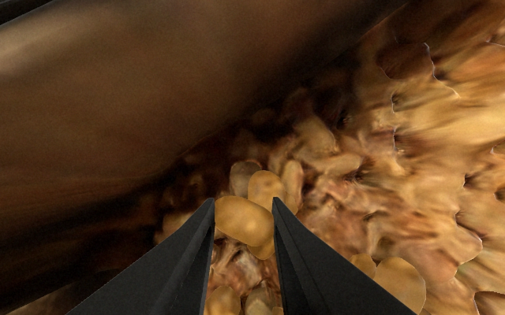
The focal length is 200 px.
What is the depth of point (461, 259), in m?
0.095
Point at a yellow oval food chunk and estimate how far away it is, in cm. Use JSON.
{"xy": [245, 218], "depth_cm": 10.3}
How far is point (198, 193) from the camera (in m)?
0.159
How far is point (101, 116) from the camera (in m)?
0.076
